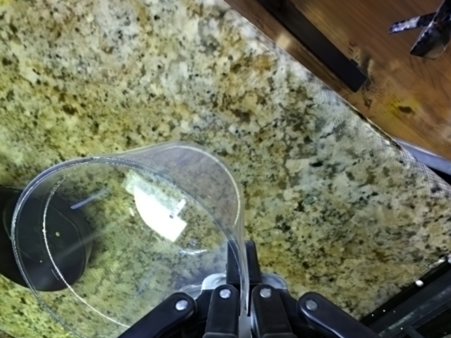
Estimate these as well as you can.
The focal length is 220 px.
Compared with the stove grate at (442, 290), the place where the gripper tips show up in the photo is higher.
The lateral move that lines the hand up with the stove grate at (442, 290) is 0.240 meters right.
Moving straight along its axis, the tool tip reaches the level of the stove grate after 0.083 meters.
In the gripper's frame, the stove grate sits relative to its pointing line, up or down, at 0.117 meters down.
